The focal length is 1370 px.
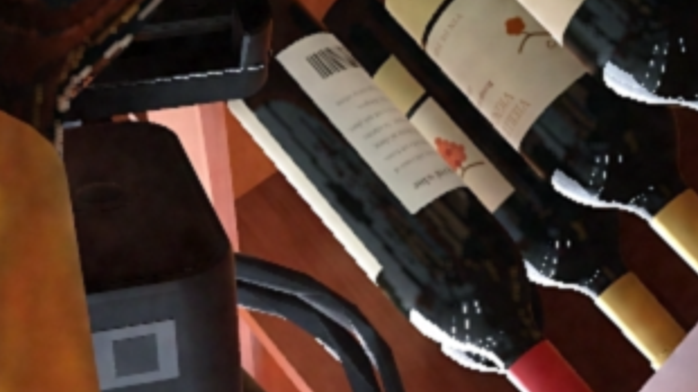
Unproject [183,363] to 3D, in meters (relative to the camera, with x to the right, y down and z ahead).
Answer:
(-0.017, 0.017, 0.140)

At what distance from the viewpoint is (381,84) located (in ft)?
2.710

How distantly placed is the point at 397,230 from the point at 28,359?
2.039ft

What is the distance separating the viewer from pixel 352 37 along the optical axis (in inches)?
32.77

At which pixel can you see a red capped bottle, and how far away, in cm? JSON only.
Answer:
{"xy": [395, 210], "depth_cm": 70.3}

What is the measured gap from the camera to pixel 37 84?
9.6cm

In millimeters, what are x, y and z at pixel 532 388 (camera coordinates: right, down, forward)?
(91, 96, 693)

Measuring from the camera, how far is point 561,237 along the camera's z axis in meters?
0.781

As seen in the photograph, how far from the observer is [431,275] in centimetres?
69.3

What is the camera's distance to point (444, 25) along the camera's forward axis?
72.4 centimetres

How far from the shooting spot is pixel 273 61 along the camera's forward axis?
0.734 meters

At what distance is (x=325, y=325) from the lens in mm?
250
